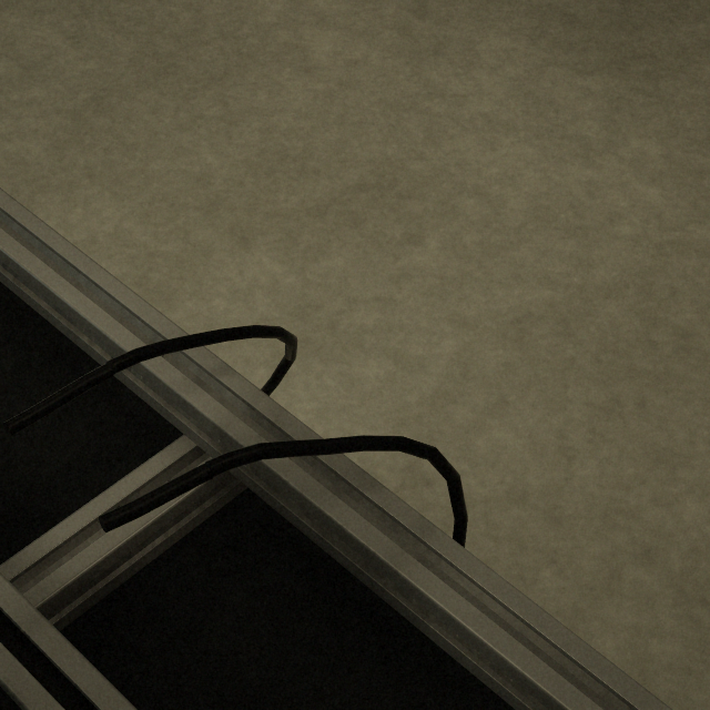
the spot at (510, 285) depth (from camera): 1.42 meters
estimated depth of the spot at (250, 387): 0.39 meters
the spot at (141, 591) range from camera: 0.39 meters
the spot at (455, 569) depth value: 0.35 meters
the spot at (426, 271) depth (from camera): 1.43 meters
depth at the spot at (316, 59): 1.71 meters
